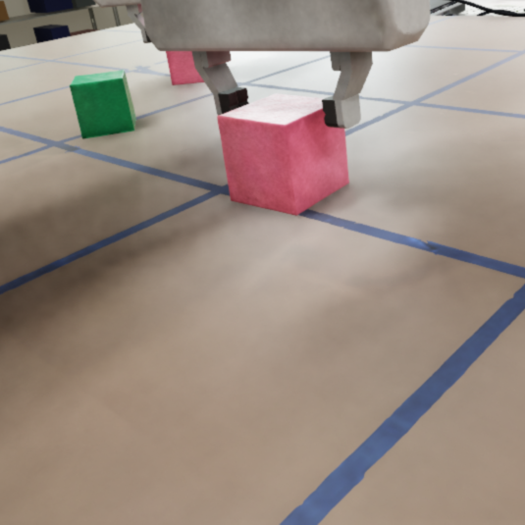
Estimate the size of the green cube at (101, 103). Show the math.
Real size ≈ 5.4 cm
Edge pixels: (75, 109), (131, 97)
Size in the image = √((131 - 75)² + (109 - 97)²) = 57 px
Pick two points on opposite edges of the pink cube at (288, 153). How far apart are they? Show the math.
Real size ≈ 8.2 cm
Edge pixels: (224, 164), (346, 144)
Size in the image = √((346 - 224)² + (164 - 144)²) = 124 px
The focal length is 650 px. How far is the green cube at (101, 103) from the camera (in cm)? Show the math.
Depth = focal length × real size / size in the image = 650 × 5.4 / 57 = 61.6 cm
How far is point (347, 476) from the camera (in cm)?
21.4
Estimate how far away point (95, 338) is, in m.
0.304
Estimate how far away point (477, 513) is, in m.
0.196
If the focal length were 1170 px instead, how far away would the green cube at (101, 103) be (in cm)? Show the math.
Depth = focal length × real size / size in the image = 1170 × 5.4 / 57 = 110.8 cm
